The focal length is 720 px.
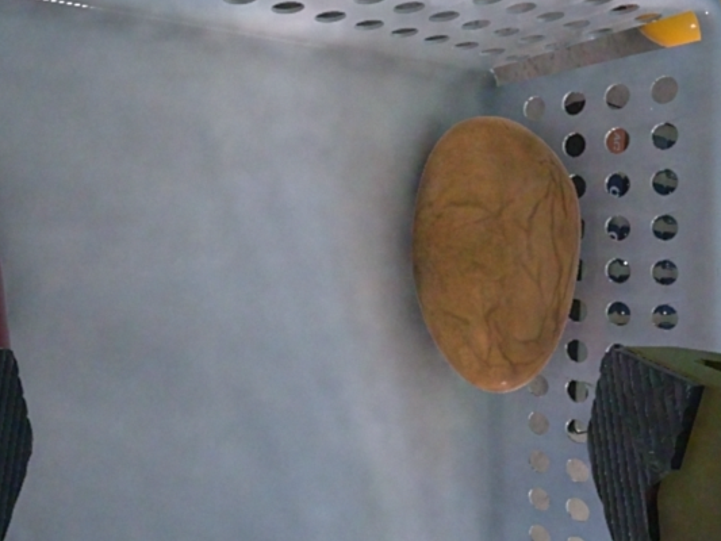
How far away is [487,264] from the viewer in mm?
226

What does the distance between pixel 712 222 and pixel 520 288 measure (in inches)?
2.46

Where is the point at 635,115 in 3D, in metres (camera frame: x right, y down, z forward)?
(0.090, -0.051, 0.242)

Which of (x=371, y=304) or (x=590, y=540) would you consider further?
(x=590, y=540)

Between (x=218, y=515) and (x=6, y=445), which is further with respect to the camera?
(x=218, y=515)

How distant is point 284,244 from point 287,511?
3.19 inches

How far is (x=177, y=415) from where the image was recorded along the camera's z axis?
19.0cm

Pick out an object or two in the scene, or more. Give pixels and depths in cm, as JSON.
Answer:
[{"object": "brown potato", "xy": [471, 238], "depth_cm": 22.8}]

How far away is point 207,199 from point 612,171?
0.138 metres

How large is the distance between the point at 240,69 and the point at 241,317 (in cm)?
7.0

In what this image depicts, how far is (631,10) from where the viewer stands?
0.713ft

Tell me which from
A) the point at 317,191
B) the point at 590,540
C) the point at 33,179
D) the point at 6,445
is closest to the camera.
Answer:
the point at 6,445

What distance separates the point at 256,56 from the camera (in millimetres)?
204

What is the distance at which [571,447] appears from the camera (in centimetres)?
26.7

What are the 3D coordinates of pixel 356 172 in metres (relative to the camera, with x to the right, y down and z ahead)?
(-0.001, -0.032, 0.234)

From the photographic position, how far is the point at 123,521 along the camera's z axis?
180 mm

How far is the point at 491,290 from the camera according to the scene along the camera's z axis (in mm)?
227

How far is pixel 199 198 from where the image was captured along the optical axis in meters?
0.193
